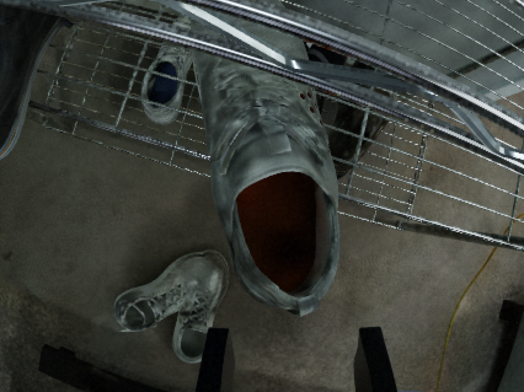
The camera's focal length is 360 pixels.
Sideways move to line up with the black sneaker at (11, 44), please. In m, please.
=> left 0.232 m
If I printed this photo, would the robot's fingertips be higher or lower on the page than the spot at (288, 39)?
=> lower
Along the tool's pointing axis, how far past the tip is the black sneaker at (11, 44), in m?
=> 0.161 m
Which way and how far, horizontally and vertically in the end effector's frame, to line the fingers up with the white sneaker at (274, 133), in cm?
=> left 1.2 cm, then up 3.9 cm
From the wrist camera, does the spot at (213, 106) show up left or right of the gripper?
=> left
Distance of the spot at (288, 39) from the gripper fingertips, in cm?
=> 24.6 cm
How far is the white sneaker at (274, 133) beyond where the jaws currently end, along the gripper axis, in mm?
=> 128 mm
